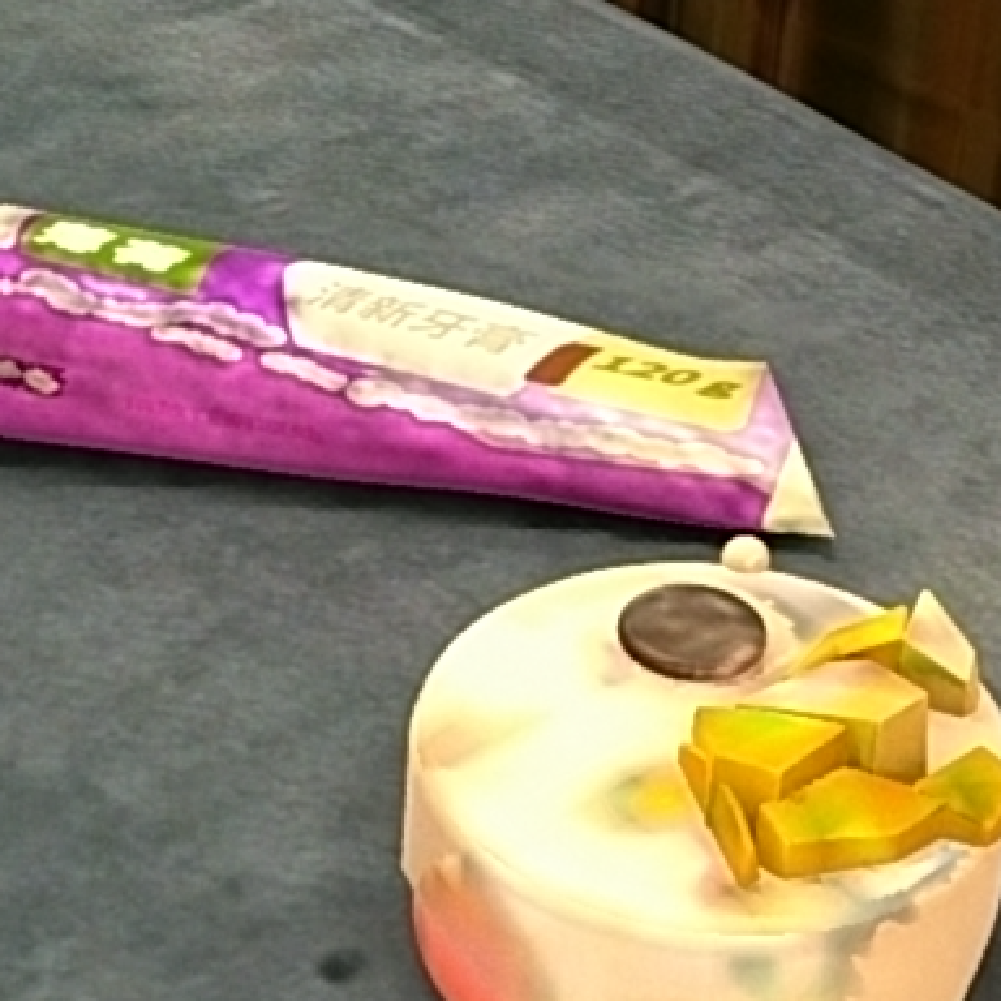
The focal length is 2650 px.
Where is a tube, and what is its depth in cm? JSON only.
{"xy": [222, 316], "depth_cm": 38.6}
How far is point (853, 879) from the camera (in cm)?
28.5
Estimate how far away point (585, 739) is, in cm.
30.1
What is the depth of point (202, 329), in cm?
38.5
